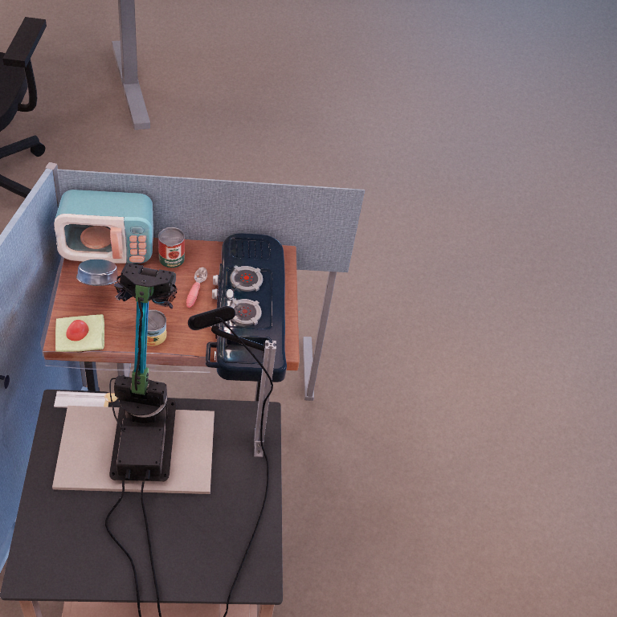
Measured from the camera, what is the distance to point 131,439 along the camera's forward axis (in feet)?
5.844

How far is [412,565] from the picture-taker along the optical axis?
2.508 m

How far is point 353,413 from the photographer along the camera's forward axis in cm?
284.4

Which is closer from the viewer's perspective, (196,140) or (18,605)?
(18,605)

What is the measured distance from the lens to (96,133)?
12.011 feet

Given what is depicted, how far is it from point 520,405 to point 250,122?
1762 millimetres

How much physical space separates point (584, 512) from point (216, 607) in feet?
4.461

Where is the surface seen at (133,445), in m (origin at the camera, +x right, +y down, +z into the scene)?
(-0.360, 0.282, 1.773)

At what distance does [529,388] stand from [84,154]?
2.008 metres

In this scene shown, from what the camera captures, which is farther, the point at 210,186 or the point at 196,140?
the point at 196,140

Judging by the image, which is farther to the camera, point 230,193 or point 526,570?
point 526,570

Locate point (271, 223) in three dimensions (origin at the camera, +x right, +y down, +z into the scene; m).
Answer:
(-0.098, -0.222, 2.256)

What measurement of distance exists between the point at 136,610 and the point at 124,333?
70.3 centimetres

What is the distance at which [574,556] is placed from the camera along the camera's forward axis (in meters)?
2.585

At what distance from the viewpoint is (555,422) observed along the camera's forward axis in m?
2.912

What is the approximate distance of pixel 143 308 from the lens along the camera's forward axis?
5.453 feet

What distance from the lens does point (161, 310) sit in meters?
2.104

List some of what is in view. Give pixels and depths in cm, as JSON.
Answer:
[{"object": "tomato sauce can", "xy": [172, 255], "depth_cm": 217.0}, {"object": "silver metal pan", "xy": [87, 268], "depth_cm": 202.6}, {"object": "green folded cloth", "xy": [98, 334], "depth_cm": 202.3}, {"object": "toy microwave", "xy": [108, 222], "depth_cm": 208.4}]
